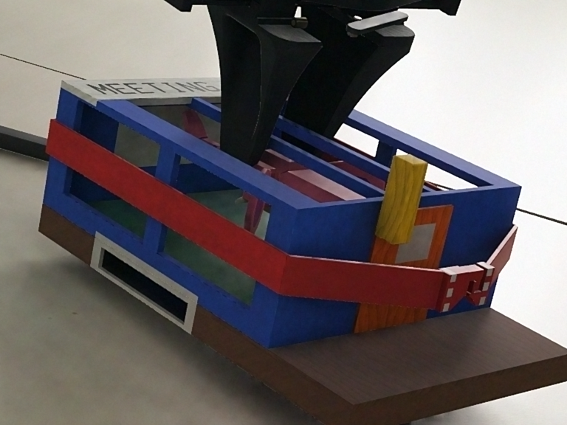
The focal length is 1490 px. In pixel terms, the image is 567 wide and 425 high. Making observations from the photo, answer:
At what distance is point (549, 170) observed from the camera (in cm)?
102.3

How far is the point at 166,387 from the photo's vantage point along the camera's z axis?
1.934 ft

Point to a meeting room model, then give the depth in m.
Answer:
(159, 213), 0.613 m

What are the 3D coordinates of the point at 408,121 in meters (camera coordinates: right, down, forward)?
(0.089, -0.065, 1.056)

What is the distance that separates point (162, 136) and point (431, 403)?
154 millimetres

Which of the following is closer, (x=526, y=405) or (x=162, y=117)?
(x=526, y=405)

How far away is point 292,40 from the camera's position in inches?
23.53

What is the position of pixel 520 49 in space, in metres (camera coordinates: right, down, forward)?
(0.222, -0.152, 1.392)

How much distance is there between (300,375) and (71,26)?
1.898 feet

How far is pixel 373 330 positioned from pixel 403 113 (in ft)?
1.570

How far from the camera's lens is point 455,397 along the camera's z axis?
58.5cm

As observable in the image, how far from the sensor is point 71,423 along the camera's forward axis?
0.545m

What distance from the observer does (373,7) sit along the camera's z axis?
60.9cm

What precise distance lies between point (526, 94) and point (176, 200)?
67.2cm

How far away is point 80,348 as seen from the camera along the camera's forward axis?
0.603 m

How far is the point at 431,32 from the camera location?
4.488 feet

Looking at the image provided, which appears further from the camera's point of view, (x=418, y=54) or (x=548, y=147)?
(x=418, y=54)

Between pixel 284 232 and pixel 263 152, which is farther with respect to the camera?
pixel 263 152
